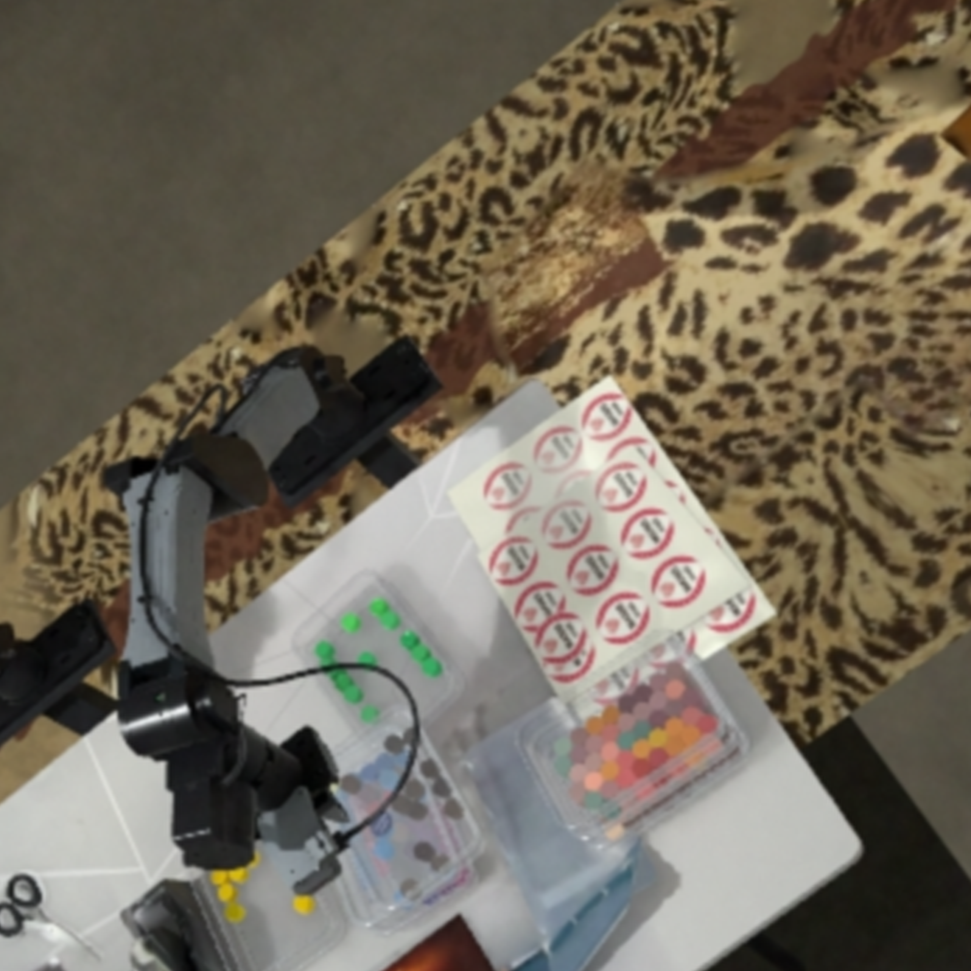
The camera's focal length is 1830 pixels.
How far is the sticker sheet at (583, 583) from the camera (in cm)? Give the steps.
Real size ≈ 19.7 cm
Opposite edges: (518, 625), (692, 514)
Size in pixels = √((692 - 518)² + (625 - 514)²) = 206 px
Distance from the camera = focal length · real size / size in pixels = 1830 · 19.7 / 206 = 175.0 cm
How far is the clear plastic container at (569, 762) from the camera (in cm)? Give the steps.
Real size ≈ 17.0 cm
Opposite edges: (537, 784), (702, 676)
Size in pixels = √((702 - 537)² + (784 - 676)²) = 197 px
Distance from the camera = focal length · real size / size in pixels = 1830 · 17.0 / 197 = 157.9 cm
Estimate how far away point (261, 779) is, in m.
1.531
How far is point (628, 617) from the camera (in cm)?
171.5
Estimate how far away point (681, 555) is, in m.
1.712
